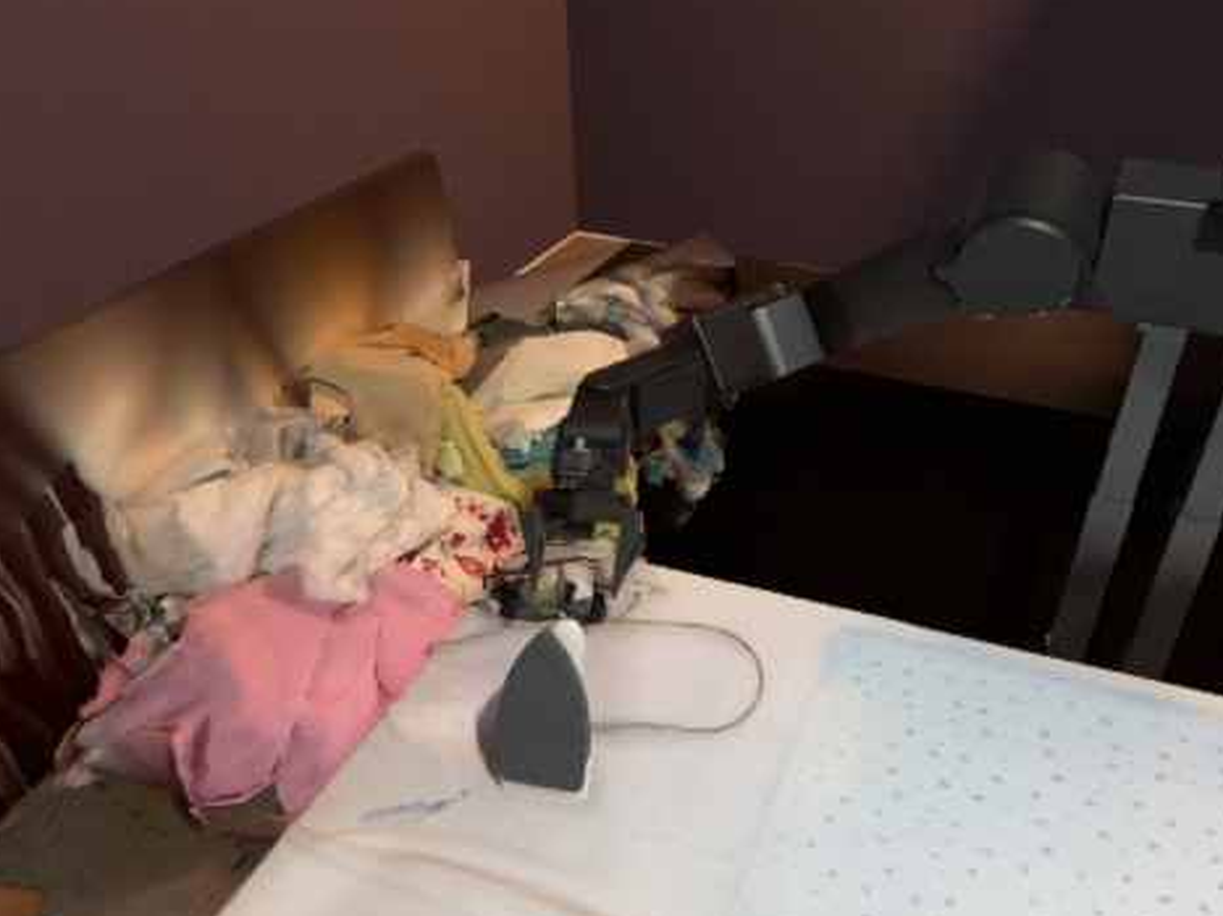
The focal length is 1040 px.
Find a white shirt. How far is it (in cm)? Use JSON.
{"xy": [216, 505], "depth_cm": 148.8}
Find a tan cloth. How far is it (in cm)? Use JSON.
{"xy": [394, 368], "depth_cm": 167.7}
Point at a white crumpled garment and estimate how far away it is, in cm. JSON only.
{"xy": [376, 499], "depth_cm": 155.8}
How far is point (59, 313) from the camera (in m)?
2.317
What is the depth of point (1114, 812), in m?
0.994
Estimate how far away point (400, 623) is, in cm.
143.1
